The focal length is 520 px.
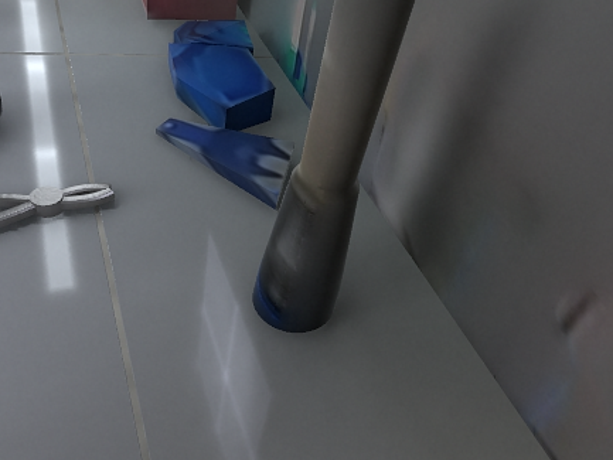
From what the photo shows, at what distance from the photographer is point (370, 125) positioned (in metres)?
0.223

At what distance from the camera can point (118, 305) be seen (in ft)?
0.960

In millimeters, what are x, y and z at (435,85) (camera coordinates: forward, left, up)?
(316, -80, 89)

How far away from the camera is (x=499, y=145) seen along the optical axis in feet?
0.900

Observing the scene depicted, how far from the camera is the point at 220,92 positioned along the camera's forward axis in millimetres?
424

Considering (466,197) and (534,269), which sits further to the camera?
(466,197)

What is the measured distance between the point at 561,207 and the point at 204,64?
0.325 meters

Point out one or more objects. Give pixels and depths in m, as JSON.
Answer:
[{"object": "blue faceted block", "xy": [224, 101], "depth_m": 0.416}, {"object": "grey pliers", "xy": [31, 205], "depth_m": 0.322}]

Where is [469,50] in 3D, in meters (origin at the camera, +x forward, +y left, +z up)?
(0.285, -0.092, 0.101)

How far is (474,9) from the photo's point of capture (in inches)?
10.91

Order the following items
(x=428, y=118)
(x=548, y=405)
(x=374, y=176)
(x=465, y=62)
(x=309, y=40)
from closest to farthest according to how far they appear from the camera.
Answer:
(x=548, y=405) < (x=465, y=62) < (x=428, y=118) < (x=374, y=176) < (x=309, y=40)

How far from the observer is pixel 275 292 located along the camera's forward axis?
0.283 m

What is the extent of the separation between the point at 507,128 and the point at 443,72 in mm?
62

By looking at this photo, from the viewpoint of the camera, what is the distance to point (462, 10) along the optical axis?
0.286m

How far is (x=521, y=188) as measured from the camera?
26.4cm

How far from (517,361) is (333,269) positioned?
0.116 metres

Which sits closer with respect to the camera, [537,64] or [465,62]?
[537,64]

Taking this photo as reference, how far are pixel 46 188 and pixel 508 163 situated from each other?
27.3 centimetres
